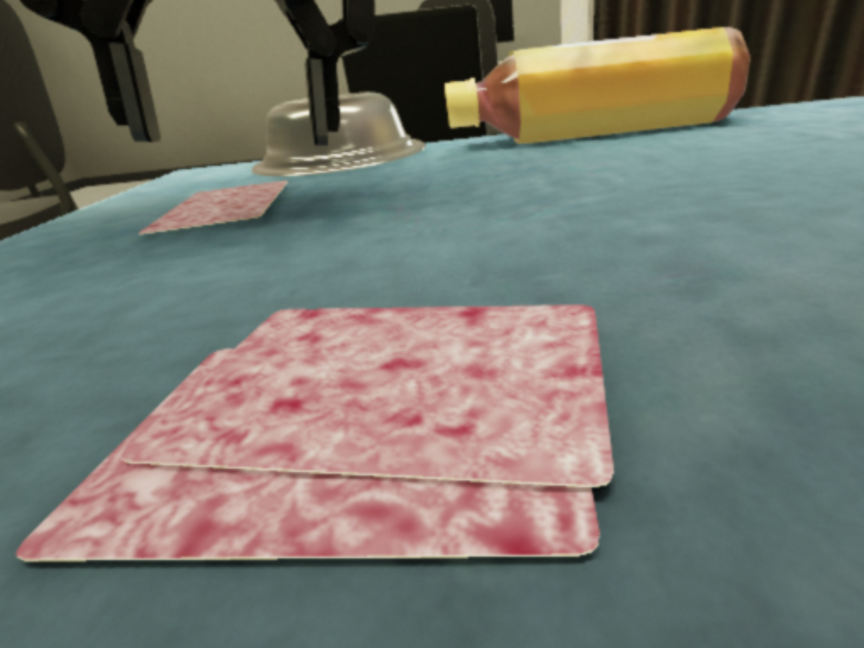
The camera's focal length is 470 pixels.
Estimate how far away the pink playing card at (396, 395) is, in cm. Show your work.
Physical span ≈ 8.6 cm
Opposite edges: (183, 395), (605, 395)
Span in the image = 605 - 183 = 422 px
Distance = focal length × physical span / span in the image = 470 × 8.6 / 422 = 9.6 cm
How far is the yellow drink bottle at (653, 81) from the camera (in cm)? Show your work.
Physical span ≈ 18.4 cm
Opposite edges: (478, 101), (749, 71)
Span in the image = √((749 - 478)² + (101 - 71)²) = 273 px
Distance = focal length × physical span / span in the image = 470 × 18.4 / 273 = 31.7 cm
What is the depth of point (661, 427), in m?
0.082
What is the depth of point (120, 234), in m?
0.233
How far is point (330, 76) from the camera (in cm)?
22.5
